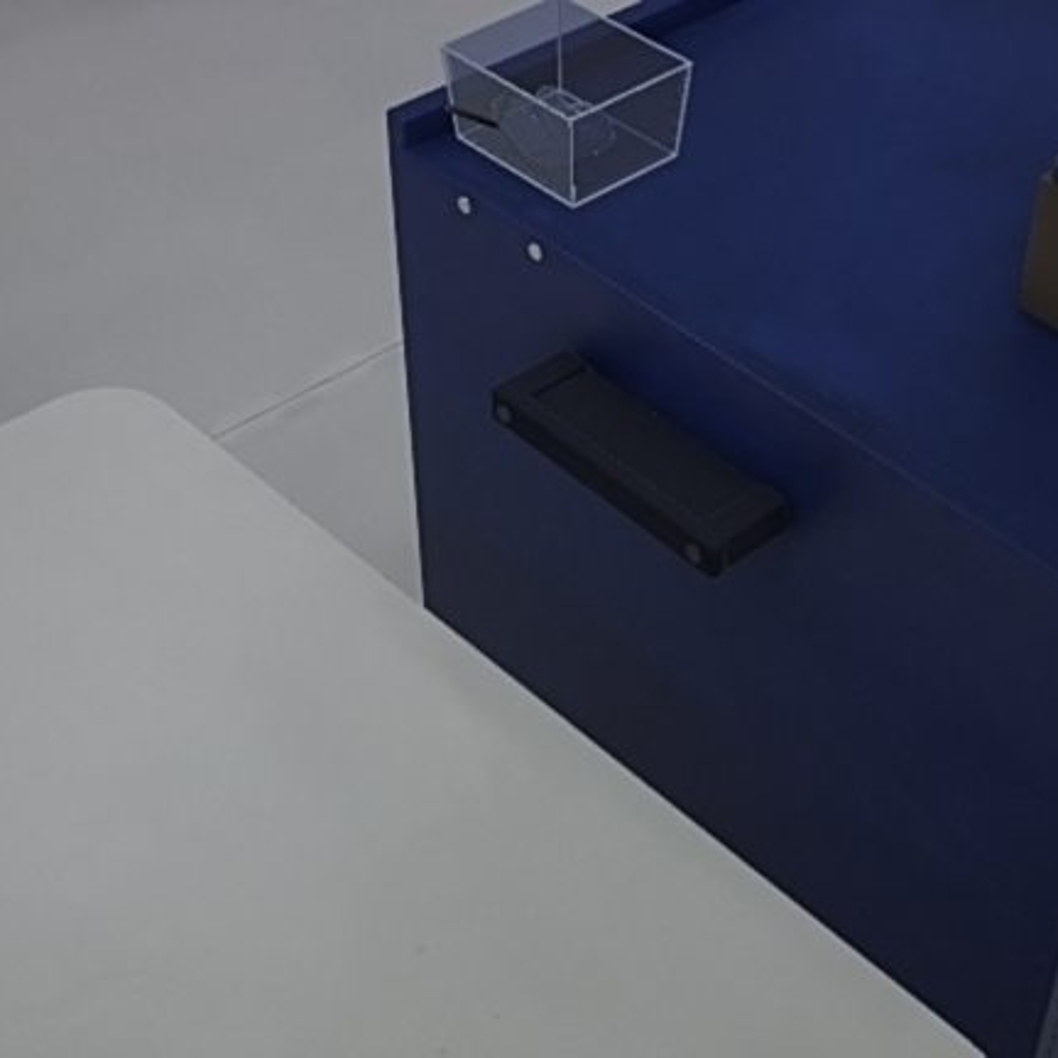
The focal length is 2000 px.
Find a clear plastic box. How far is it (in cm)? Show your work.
Position in the image: (615, 60)
Edges: (449, 39), (673, 156)
Size in the image = sqrt((673 - 449)^2 + (156 - 39)^2) = 253 px
Actual size: about 11.1 cm
Distance from the camera = focal length * actual size / size in the image = 2000 * 11.1 / 253 = 87.7 cm
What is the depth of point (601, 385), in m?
0.849
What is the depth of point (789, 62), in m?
0.956
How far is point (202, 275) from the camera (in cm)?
230.8
